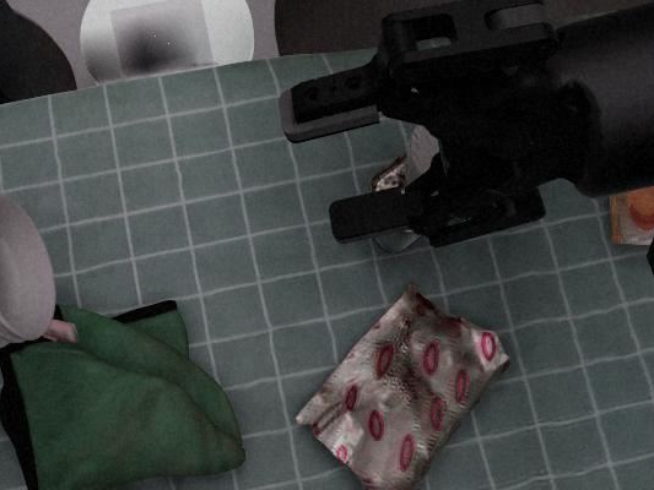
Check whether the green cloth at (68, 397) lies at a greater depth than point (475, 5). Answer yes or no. Yes.
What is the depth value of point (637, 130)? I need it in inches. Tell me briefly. 11 inches.
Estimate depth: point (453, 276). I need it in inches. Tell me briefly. Approximately 24 inches.
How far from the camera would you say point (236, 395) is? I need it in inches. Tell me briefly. The camera is 23 inches from point (236, 395).
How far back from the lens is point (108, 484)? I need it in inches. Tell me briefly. 20 inches.
